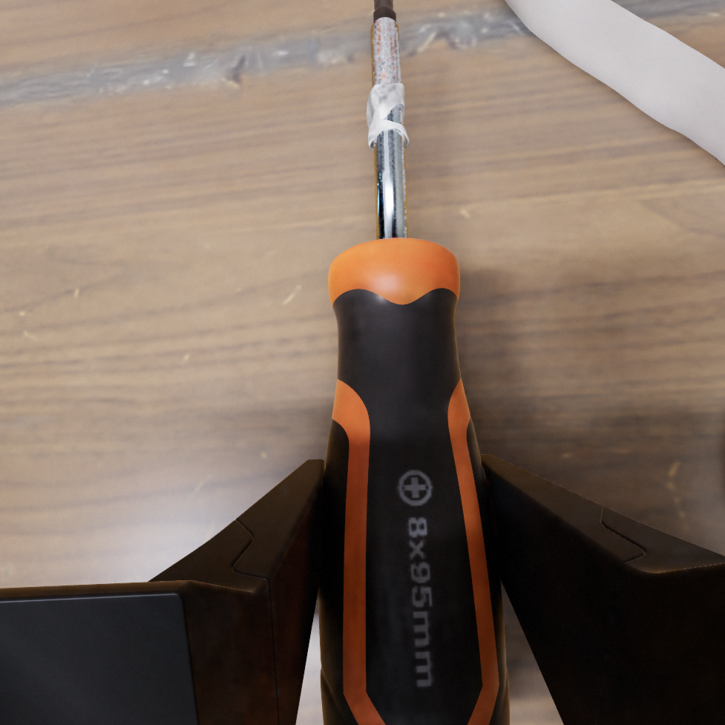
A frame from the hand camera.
Depth check: which is nearer the camera, the screwdriver at pixel [449, 645] or the masking tape at pixel [717, 103]? the screwdriver
What distance separates point [335, 703] from the camera? about 3.2 in
Is it the case that point [479, 96] lies farther from the camera than point [403, 620]? yes
If you measured straight from the masking tape at pixel [717, 103] to the screwdriver at pixel [449, 645] with a ruler, what would you get? about 6.7 in
Give the depth of point [586, 456] relative to the camera. about 5.3 in
Which one is closer to the lens, point [458, 441] or point [172, 560], in this image? point [458, 441]
